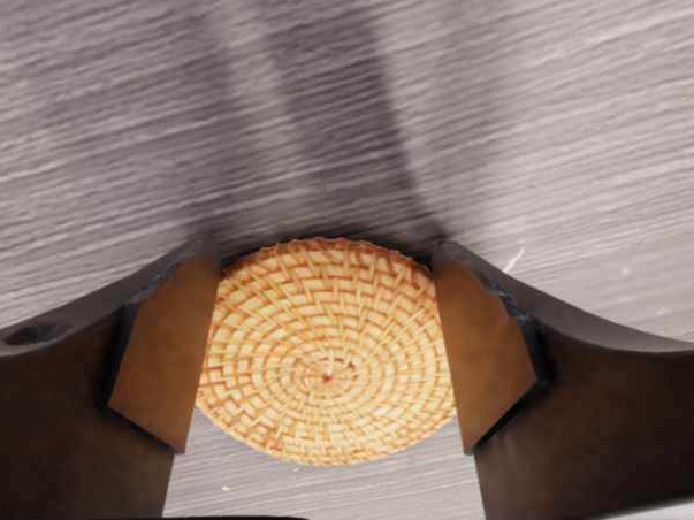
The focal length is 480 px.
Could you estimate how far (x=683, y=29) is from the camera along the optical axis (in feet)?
0.385

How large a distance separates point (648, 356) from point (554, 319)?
30 mm

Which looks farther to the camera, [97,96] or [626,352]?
[97,96]

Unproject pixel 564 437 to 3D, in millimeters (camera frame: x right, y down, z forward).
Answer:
(34, 28, 76)

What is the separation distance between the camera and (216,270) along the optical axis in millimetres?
144

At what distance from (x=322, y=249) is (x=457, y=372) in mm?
52

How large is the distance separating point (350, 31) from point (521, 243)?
8.2 centimetres

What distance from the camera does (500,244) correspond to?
152 millimetres

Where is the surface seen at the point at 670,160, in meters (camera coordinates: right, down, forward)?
(0.093, -0.029, 0.136)

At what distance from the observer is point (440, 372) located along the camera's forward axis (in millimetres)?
173

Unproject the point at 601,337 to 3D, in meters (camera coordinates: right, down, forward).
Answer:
(0.039, 0.012, 0.073)

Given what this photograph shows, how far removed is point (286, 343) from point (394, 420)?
56mm

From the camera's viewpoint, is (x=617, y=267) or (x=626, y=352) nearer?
(x=626, y=352)

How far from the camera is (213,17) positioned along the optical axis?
117mm

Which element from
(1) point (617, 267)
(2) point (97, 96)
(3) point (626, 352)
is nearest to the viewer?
(3) point (626, 352)

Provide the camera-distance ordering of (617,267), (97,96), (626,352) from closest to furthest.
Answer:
(626,352) → (97,96) → (617,267)

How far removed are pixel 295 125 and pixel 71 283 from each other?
0.308 ft

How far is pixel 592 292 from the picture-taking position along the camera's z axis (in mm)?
162

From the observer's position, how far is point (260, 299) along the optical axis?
15.5 centimetres

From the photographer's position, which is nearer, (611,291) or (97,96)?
(97,96)

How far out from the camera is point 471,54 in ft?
0.397

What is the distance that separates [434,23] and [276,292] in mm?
89

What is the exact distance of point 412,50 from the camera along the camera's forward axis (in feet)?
0.395
